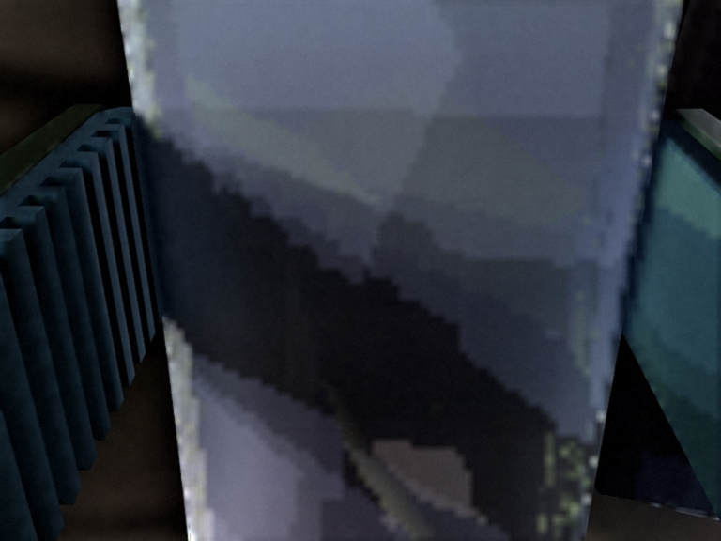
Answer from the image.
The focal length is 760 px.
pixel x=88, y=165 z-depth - 0.07 m
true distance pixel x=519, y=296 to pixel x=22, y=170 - 0.05 m
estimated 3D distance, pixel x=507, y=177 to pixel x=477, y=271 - 0.01 m
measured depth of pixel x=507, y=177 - 0.07 m
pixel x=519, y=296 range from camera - 0.08 m
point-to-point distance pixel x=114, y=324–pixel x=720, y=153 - 0.06 m
